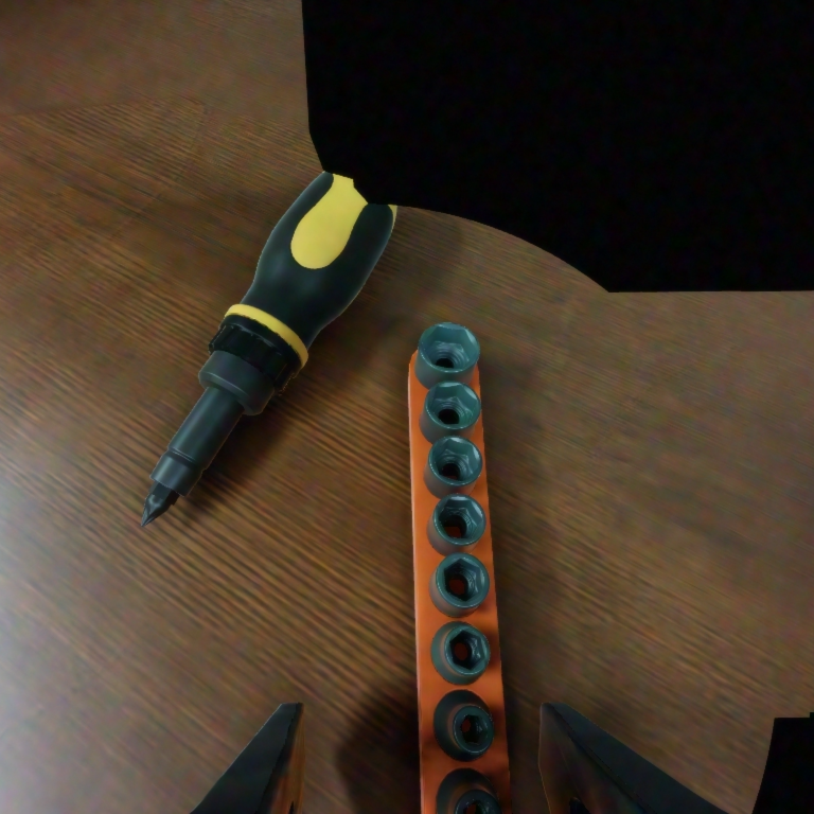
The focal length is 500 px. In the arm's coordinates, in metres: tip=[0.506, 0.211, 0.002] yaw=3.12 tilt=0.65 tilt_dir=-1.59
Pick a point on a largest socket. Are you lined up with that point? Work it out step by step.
Largest socket: at (435, 359)
Where the gripper would land if lowered vertically: (415, 731)
Offset right in the image ≈ 0.008 m
Offset up in the image ≈ 0.085 m
Image right, in the arm's axes = (cos(yaw), sin(yaw)) = (cos(3.12), sin(3.12)) = (-1.000, 0.022)
Image up, in the arm's axes = (-sin(yaw), cos(yaw)) = (-0.022, -1.000)
Move = offset right × image right + offset up × image up = 0.008 × (-1.000, 0.022) + 0.085 × (-0.022, -1.000) = (-0.010, -0.085) m
Goal = tip + move = (0.506, 0.211) + (-0.010, -0.085) = (0.496, 0.126) m
Distance to move = √((-0.010)² + (-0.085)²) = 0.086 m
Lined up (within 0.02 m)? 0.086 ≥ 0.02, so no
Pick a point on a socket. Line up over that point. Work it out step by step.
Socket: at (471, 638)
Where the gripper would land if lowered vertically: (415, 731)
Offset right in the image ≈ 0.010 m
Offset up in the image ≈ 0.016 m
Image right, in the arm's axes = (cos(yaw), sin(yaw)) = (cos(3.12), sin(3.12)) = (-1.000, 0.022)
Image up, in the arm's axes = (-sin(yaw), cos(yaw)) = (-0.022, -1.000)
Move = offset right × image right + offset up × image up = 0.010 × (-1.000, 0.022) + 0.016 × (-0.022, -1.000) = (-0.010, -0.016) m
Goal = tip + move = (0.506, 0.211) + (-0.010, -0.016) = (0.496, 0.195) m
Distance to move = √((-0.010)² + (-0.016)²) = 0.019 m
Lined up before moving (within 0.02 m)? 0.019 < 0.02, so yes
